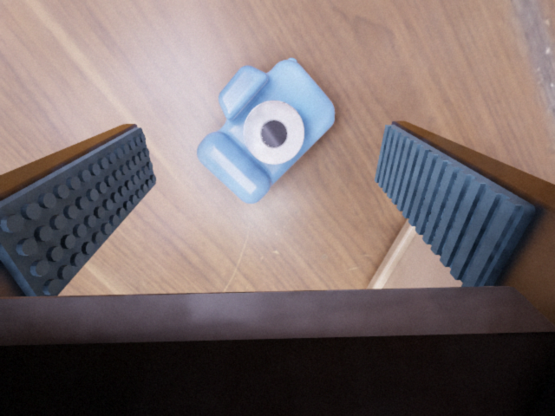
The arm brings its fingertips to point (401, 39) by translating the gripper 8.6 centimetres right, 4.1 centimetres up and 8.7 centimetres forward.
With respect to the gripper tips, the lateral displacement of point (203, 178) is 4.8 centimetres left.
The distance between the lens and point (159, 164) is 18.7 centimetres.
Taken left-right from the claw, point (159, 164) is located 7.8 centimetres left.
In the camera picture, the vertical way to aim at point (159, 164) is down.
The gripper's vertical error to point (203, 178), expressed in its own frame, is 4.5 centimetres down.
